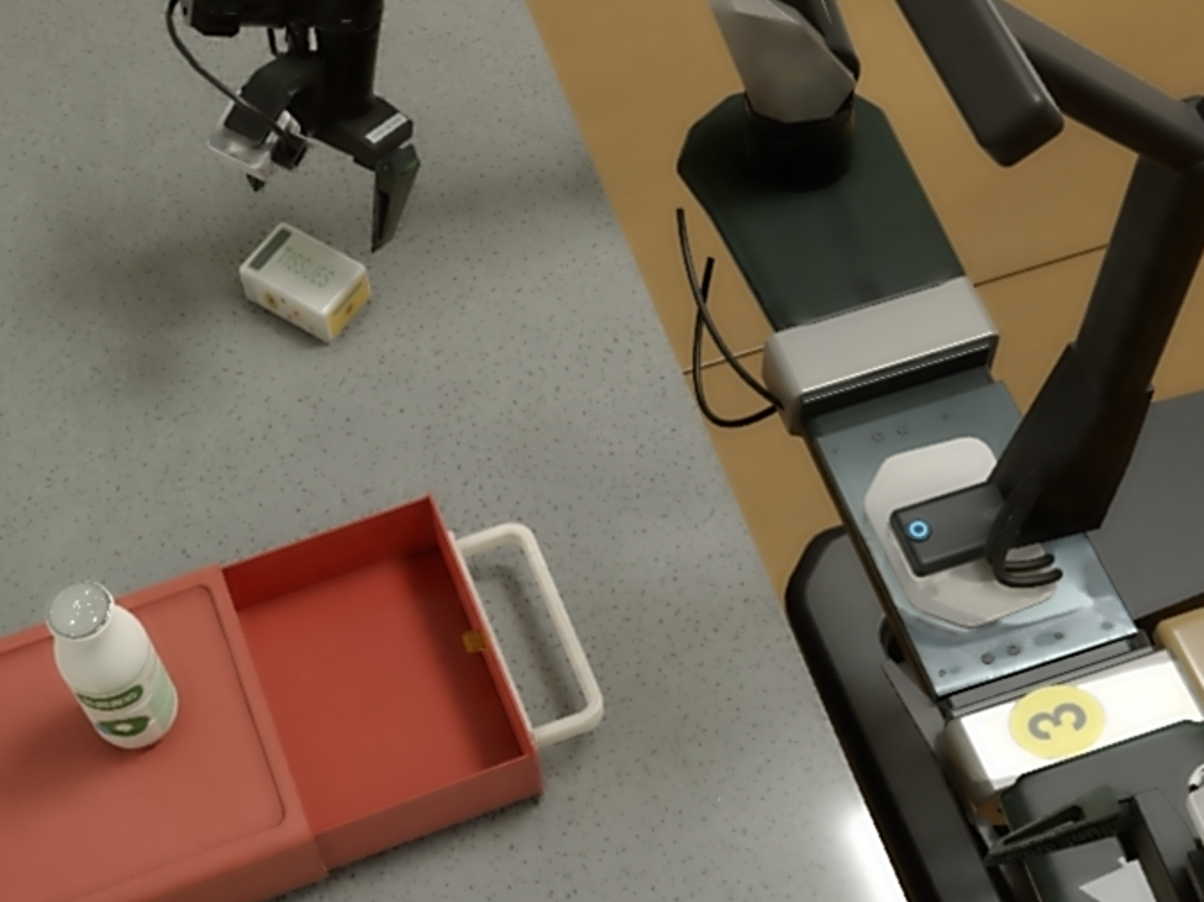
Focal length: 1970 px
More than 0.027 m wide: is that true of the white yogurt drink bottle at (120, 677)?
yep
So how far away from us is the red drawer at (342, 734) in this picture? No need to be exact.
1.2 m
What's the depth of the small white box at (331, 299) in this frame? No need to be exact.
1.4 m
